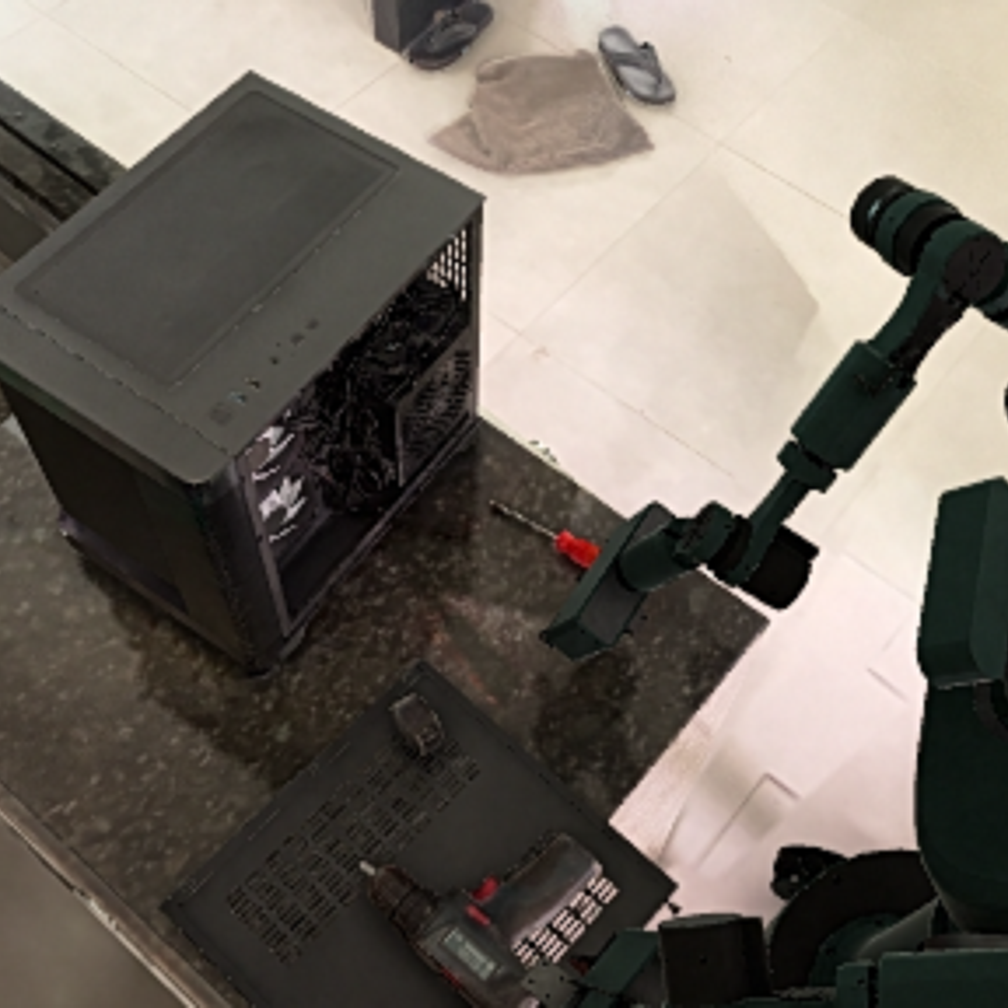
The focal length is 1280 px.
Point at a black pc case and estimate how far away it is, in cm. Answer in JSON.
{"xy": [306, 502], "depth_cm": 132.3}
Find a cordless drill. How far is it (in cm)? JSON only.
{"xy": [463, 929], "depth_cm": 113.8}
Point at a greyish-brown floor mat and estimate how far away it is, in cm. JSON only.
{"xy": [505, 131], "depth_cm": 301.7}
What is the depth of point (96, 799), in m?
1.236
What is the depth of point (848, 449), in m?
1.009
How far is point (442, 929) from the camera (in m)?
1.137
